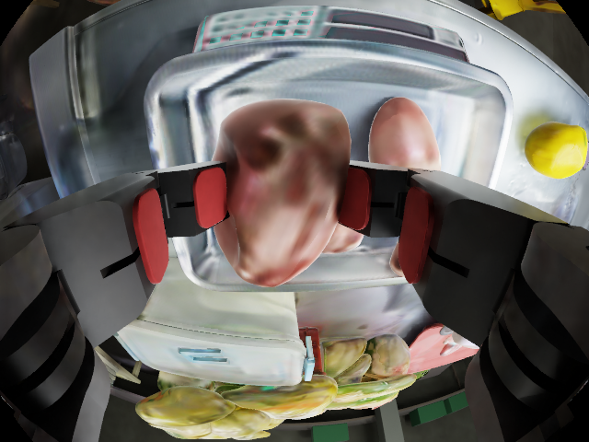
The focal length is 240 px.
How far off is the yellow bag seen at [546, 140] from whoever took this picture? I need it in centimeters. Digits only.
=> 23
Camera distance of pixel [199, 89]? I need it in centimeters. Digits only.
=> 18
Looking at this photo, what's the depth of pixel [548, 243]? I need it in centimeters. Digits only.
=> 2
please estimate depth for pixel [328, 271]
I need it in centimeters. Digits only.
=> 28
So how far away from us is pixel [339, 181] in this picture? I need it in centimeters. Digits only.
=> 13
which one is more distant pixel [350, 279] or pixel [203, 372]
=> pixel [203, 372]
